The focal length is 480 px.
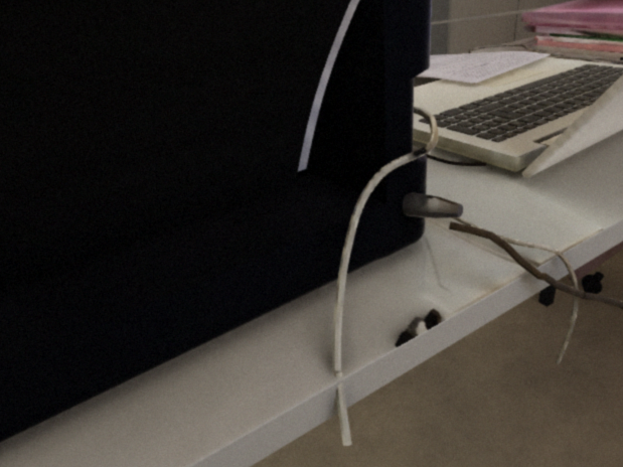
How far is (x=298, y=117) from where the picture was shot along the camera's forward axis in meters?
0.278

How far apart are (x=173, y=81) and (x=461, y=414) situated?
1047mm

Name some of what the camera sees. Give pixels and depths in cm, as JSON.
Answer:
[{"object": "white printed pages", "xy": [475, 68], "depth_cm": 68.1}]

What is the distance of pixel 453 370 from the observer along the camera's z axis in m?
1.164

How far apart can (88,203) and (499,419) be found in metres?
1.040

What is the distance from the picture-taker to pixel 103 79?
191 mm

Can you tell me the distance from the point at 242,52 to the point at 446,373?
1097 mm

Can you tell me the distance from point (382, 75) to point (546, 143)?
0.781 ft

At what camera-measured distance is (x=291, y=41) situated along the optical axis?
0.738ft

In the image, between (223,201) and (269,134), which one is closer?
(269,134)

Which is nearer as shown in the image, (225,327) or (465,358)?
(225,327)

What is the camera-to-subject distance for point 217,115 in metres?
0.243

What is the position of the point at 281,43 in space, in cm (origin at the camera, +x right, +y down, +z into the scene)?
(-1.4, -8.8, 22.3)

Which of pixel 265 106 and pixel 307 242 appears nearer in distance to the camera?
pixel 265 106

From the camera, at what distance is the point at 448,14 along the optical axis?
211.1 centimetres

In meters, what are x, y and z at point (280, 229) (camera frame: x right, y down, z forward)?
(-0.019, -0.002, 0.287)

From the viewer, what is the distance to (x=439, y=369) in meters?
1.172

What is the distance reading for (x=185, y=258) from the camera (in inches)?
10.65
